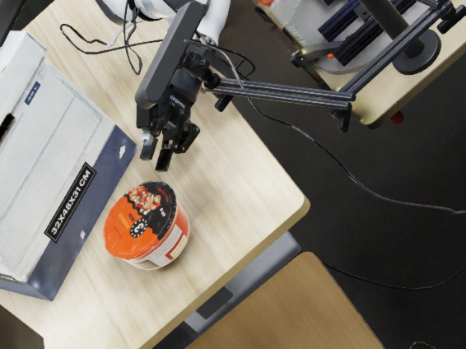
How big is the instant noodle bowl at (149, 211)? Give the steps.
Physical size ≈ 13.6 cm
Edge pixels: (106, 250), (182, 208)
Size in the image = sqrt((182 - 106)^2 + (250 - 208)^2) = 87 px
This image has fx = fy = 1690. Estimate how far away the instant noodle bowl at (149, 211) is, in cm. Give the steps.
Distance from the camera = focal length * physical size / size in the image = 1690 * 13.6 / 87 = 264.2 cm
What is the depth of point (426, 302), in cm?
335.6
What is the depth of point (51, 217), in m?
2.754
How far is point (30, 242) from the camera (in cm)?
272.8
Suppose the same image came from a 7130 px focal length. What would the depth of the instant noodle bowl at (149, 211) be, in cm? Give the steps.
Distance from the camera = focal length * physical size / size in the image = 7130 * 13.6 / 87 = 1114.6 cm
